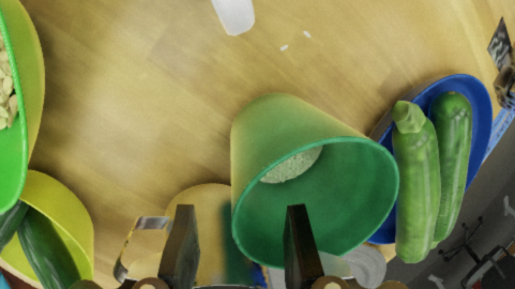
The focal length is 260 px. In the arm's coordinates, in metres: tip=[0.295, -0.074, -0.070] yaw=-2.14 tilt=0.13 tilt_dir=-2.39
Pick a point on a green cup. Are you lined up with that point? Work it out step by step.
Green cup: at (348, 181)
Spot straight below the gripper: (236, 190)
Gap right in the image ~ 0.063 m
Gap up in the image ~ -0.002 m
Image right, in the arm's axes = (cos(yaw), sin(yaw)) = (cos(-2.14), sin(-2.14)) = (-0.539, -0.842)
Image up, in the arm's axes = (-sin(yaw), cos(yaw)) = (0.842, -0.539)
Move = gap right * image right + gap up * image up = 0.063 * (-0.539, -0.842) + (-0.002) * (0.842, -0.539) = (-0.036, -0.052) m
New position = tip + move = (0.295, -0.074) + (-0.036, -0.052) = (0.259, -0.126) m
Distance to move = sqrt((-0.036)**2 + (-0.052)**2) = 0.063 m
Lined up (within 0.02 m)? 0.063 >= 0.02, so no
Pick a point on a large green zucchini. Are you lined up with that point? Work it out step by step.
Large green zucchini: at (413, 169)
Spot straight below the gripper: (236, 190)
Gap right in the image ~ 0.124 m
Gap up in the image ~ -0.008 m, ignoring height (the point only appears above the landing spot because of the viewpoint)
Image right, in the arm's axes = (cos(yaw), sin(yaw)) = (cos(-2.14), sin(-2.14)) = (-0.539, -0.842)
Image up, in the arm's axes = (-sin(yaw), cos(yaw)) = (0.842, -0.539)
Move = gap right * image right + gap up * image up = 0.124 * (-0.539, -0.842) + (-0.008) * (0.842, -0.539) = (-0.074, -0.100) m
New position = tip + move = (0.295, -0.074) + (-0.074, -0.100) = (0.221, -0.174) m
Distance to move = sqrt((-0.074)**2 + (-0.100)**2) = 0.124 m
Lined up (within 0.02 m)? 0.124 >= 0.02, so no
